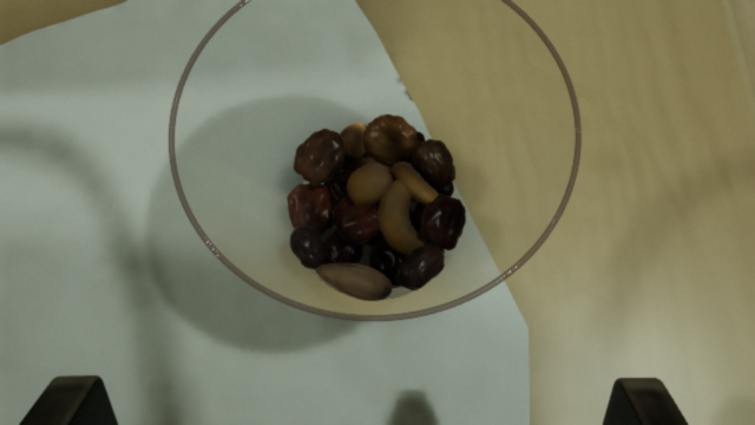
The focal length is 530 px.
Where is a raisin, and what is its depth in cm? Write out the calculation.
Location: (442, 167)
Opposite edges: (422, 142), (444, 187)
Size in the image = sqrt((444 - 422)^2 + (187 - 142)^2) = 50 px
Actual size ≈ 1.6 cm
Depth = focal length * actual size / size in the image = 530 * 1.6 / 50 = 17.0 cm
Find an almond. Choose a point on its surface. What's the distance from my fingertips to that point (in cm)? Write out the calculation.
Where the fingertips would meet: pixel (359, 361), depth ≈ 10.5 cm
Almond: pixel (366, 288), depth ≈ 15.2 cm
Forward = object depth - fingertip depth = 15.2 - 10.5 = 4.7 cm
Right of the fingertips ≈ 0.0 cm
Down from the fingertips ≈ -0.8 cm
Distance = sqrt(forward^2 + right^2 + down^2) = sqrt(4.7^2 + 0.0^2 + (-0.8)^2) = 4.8 cm
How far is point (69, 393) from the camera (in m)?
0.084
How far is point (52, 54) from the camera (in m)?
0.200
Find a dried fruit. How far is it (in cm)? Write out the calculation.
Location: (445, 229)
Opposite edges: (435, 245), (451, 197)
Size in the image = sqrt((451 - 435)^2 + (245 - 197)^2) = 51 px
Actual size ≈ 1.5 cm
Depth = focal length * actual size / size in the image = 530 * 1.5 / 51 = 15.6 cm
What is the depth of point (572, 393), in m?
0.161
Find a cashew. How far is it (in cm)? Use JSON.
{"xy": [400, 241], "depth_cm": 15.9}
